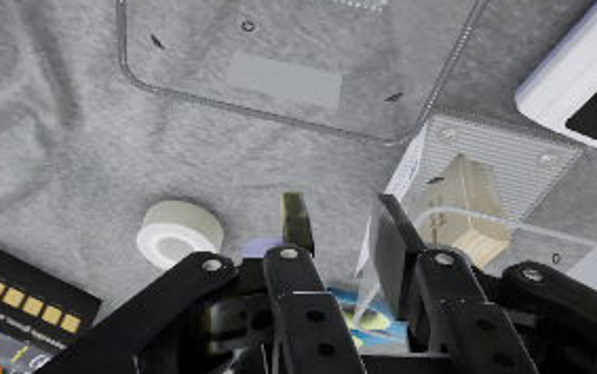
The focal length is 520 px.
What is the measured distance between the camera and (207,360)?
0.405 ft

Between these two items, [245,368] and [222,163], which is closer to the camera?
[222,163]

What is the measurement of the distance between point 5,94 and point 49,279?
0.196 m

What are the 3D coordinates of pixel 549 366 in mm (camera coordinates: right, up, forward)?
(58, -42, 132)

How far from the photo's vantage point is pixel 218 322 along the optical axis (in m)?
0.119

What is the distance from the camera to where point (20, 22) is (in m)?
0.239

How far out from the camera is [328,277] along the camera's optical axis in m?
0.375

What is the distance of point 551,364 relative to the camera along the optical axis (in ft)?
0.435

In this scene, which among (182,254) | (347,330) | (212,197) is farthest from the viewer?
(182,254)

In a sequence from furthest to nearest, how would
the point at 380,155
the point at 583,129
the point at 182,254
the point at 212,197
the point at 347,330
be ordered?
the point at 182,254, the point at 212,197, the point at 380,155, the point at 583,129, the point at 347,330

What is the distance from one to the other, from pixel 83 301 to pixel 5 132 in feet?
0.590

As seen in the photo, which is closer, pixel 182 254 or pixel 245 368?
pixel 182 254

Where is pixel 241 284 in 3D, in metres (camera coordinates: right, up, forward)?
(-0.014, -0.023, 0.123)

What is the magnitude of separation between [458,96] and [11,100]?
24.0 centimetres

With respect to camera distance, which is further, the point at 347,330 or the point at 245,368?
the point at 245,368

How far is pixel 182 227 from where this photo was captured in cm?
31.8

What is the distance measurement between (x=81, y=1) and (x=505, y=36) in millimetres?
191

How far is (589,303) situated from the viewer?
11.7 centimetres

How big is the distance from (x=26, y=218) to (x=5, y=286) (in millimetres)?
72

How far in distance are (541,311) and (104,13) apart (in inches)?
8.39

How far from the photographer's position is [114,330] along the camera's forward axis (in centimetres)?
9.6

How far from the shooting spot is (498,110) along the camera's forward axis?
0.257 meters

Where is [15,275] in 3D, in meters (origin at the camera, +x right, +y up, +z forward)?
(-0.228, -0.071, 0.402)
